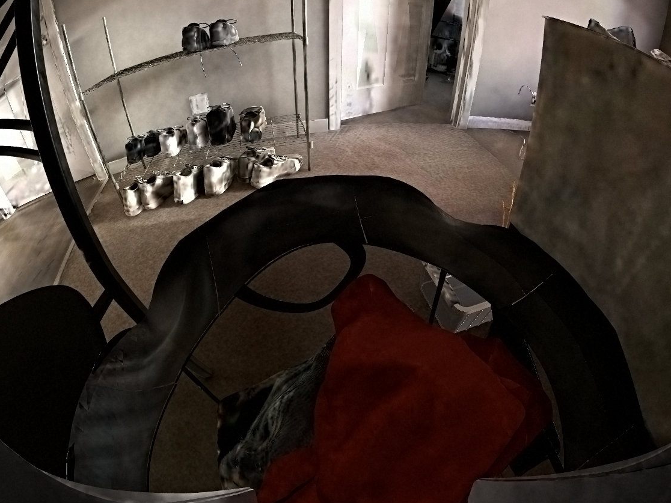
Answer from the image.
<question>Can you tell me how I should move the hand, sideways, vertically and forward or back, to get to the surface at 602,336? Roughly is fine.</question>
<answer>6 inches to the right, 1 inch up, 2 inches forward</answer>
<question>Are my finger tips less than 7 inches off from the black chair at 35,332? True or false?</question>
<answer>False</answer>
<question>How far forward along the gripper's pointing direction does the surface at 9,375 sit relative to the gripper's fingertips? Roughly is fine.</question>
<answer>Approx. 4 inches</answer>
<question>Is it a move to the right to line the TCP up with the surface at 9,375? True or false?</question>
<answer>False</answer>
